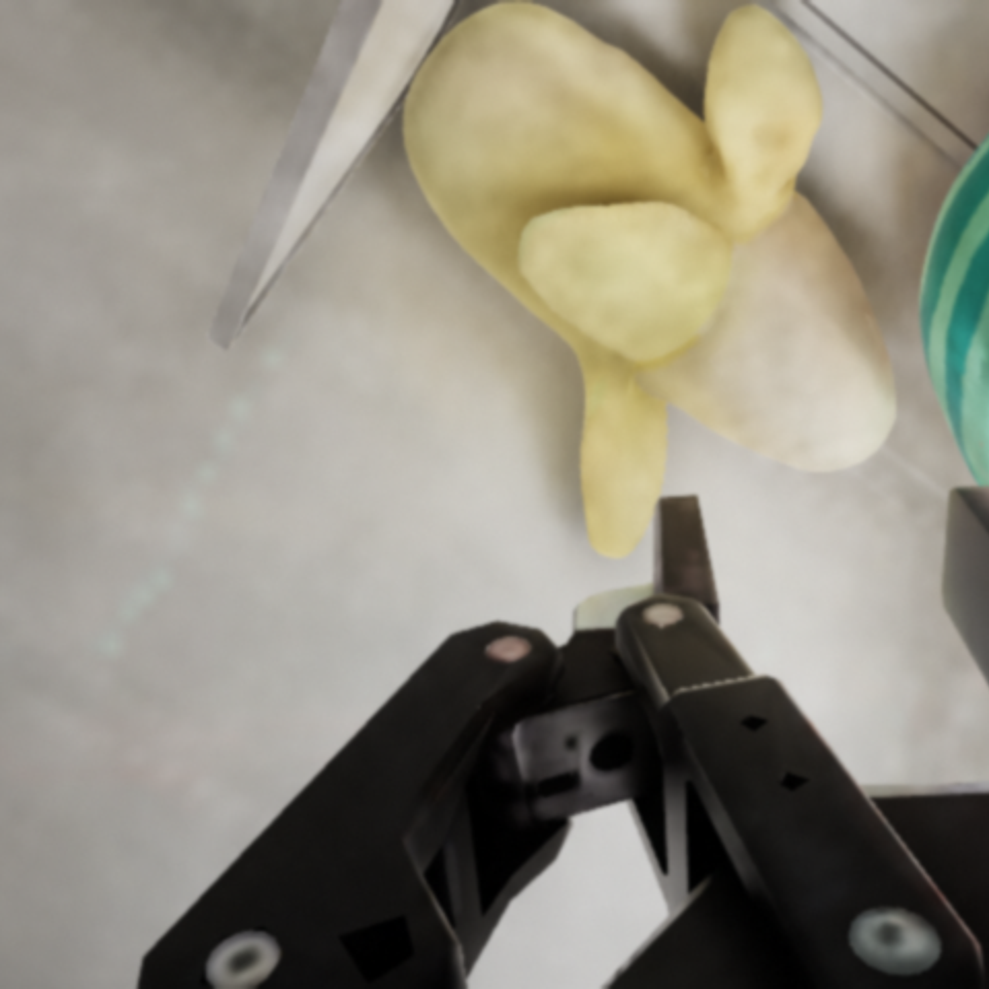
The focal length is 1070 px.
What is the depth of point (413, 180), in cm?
25.7
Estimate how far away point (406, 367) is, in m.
0.243
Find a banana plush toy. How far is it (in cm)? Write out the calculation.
Location: (534, 174)
Edges: (574, 20), (743, 447)
Span in pixels = sqrt((743 - 574)^2 + (447 - 20)^2) = 459 px
Real span ≈ 9.2 cm
Depth = focal length * real span / span in pixels = 1070 * 9.2 / 459 = 21.4 cm
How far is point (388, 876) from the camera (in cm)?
8.8
